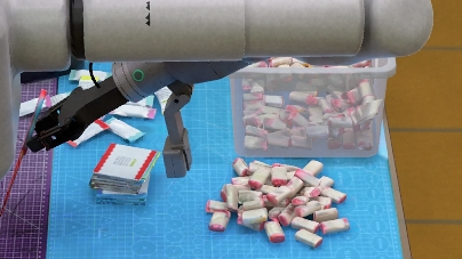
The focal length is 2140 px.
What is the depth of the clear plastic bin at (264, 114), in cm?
283.4
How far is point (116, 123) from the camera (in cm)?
291.0
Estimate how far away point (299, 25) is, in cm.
225.4
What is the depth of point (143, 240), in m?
2.709
